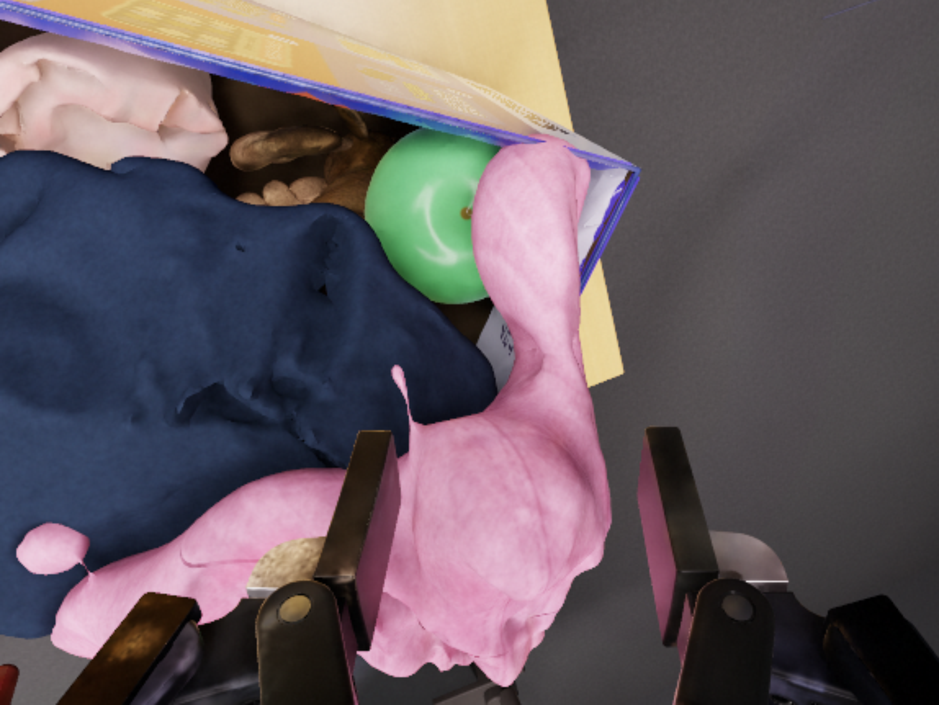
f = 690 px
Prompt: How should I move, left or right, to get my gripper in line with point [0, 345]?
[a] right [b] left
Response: b

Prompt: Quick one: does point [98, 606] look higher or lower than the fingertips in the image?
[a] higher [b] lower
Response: b

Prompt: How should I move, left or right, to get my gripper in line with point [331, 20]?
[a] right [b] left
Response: b

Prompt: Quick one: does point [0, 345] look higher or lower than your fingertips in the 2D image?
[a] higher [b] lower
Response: a

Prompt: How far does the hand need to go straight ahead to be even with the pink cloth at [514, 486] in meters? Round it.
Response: 0.02 metres.

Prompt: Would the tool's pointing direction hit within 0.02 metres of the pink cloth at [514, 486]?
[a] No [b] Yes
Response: a

